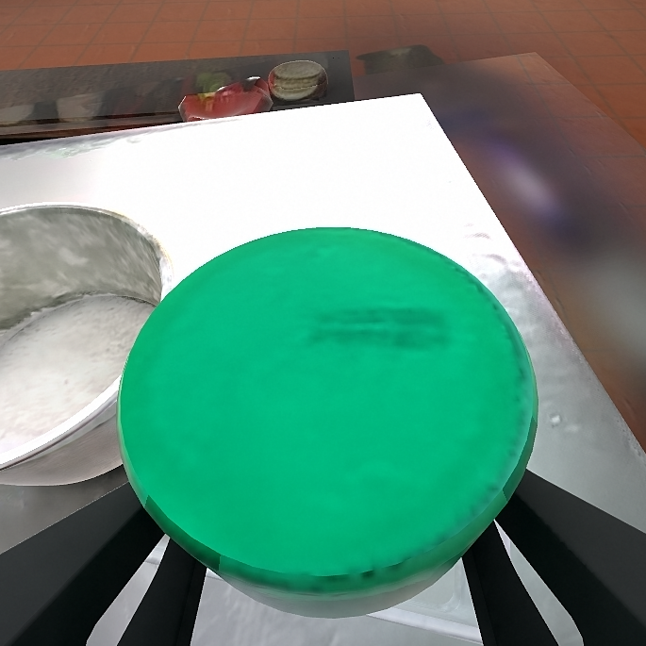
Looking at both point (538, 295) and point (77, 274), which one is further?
point (538, 295)

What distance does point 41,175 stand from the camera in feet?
1.568

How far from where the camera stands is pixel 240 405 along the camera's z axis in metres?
0.058

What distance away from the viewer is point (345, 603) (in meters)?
0.052

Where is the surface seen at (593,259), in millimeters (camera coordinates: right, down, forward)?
(902, -211, 1361)

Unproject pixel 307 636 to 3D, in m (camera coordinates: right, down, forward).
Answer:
(-0.008, 0.173, 0.237)

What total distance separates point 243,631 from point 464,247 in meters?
0.339

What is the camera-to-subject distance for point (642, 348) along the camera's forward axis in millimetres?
1172

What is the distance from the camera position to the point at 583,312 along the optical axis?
124.7 cm

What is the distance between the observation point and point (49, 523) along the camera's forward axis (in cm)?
27.5

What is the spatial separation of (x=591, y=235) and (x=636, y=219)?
20.1 centimetres

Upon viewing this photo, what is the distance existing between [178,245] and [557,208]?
152.4cm

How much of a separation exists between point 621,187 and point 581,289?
589 mm

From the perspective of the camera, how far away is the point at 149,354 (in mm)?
63

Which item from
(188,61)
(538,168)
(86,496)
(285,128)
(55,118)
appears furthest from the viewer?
(538,168)

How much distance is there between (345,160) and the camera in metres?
0.474

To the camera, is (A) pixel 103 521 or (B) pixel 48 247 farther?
(B) pixel 48 247

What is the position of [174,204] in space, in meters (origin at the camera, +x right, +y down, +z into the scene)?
(-0.157, -0.126, 0.443)

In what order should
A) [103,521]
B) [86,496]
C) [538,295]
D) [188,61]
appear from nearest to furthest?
[103,521], [86,496], [538,295], [188,61]

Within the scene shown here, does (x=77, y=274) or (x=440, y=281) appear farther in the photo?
(x=77, y=274)

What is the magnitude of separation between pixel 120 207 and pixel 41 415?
23.7cm

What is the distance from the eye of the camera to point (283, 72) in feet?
3.785

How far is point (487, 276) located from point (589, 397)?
0.127 m
